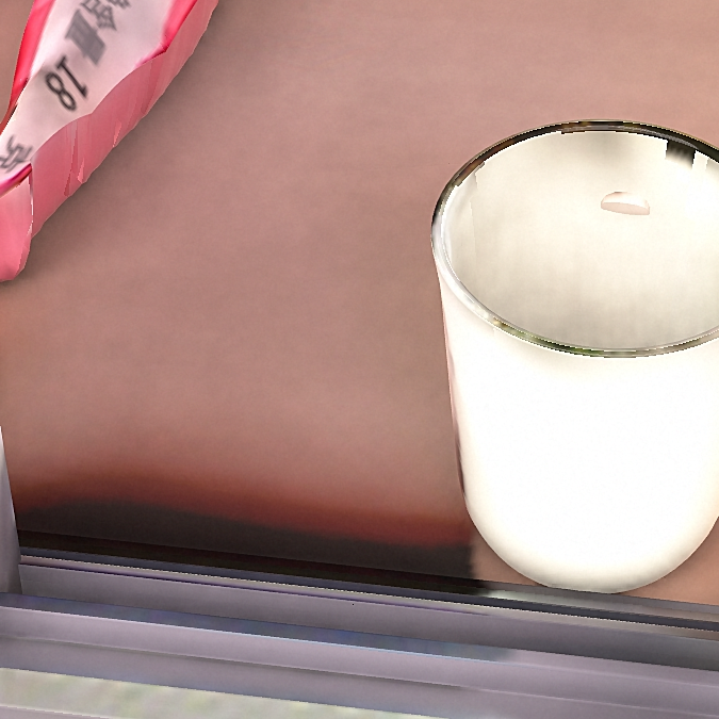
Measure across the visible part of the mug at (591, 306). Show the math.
Physical span ≈ 12.0 cm
Edges: (522, 573), (640, 122)
Apparent span = √((640 − 522)² + (573 − 122)²) = 466 px
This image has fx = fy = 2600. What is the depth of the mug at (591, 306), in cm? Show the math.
Depth = focal length × physical span / apparent span = 2600 × 12.0 / 466 = 67.0 cm
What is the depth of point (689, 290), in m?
0.683
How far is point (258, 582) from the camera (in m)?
0.660
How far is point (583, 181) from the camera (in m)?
0.673
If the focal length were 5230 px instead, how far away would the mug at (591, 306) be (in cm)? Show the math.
Depth = focal length × physical span / apparent span = 5230 × 12.0 / 466 = 134.7 cm
